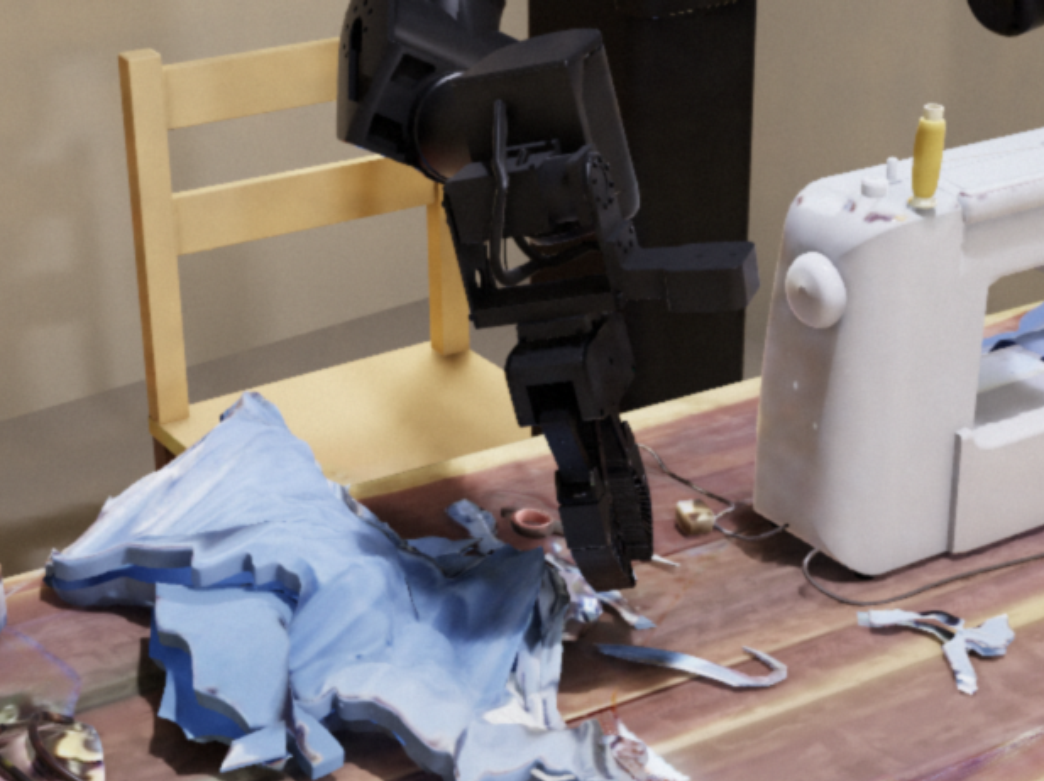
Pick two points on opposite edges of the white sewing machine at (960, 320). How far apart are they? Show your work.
Physical span ≈ 28.1 cm
Opposite edges: (960, 147), (960, 552)
Apparent span = 552 − 147 = 405 px
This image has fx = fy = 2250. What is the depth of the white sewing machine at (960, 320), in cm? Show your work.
Distance = focal length × physical span ÷ apparent span = 2250 × 28.1 ÷ 405 = 156.1 cm
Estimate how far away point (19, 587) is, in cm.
155.2
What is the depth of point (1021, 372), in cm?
165.8
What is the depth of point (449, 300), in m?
2.779
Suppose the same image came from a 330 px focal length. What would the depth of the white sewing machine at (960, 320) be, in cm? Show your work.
Distance = focal length × physical span ÷ apparent span = 330 × 28.1 ÷ 405 = 22.9 cm
